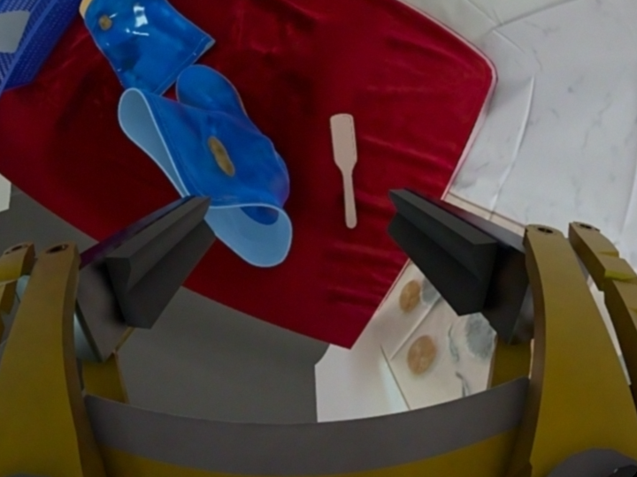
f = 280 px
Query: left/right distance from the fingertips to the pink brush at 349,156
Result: 73 mm to the right
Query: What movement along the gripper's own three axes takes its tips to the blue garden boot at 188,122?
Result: 93 mm to the left, 51 mm up, 97 mm forward
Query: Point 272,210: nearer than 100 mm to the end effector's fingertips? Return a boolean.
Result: False
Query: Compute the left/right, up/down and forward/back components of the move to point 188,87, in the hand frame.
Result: 159 mm to the left, 116 mm up, 261 mm forward
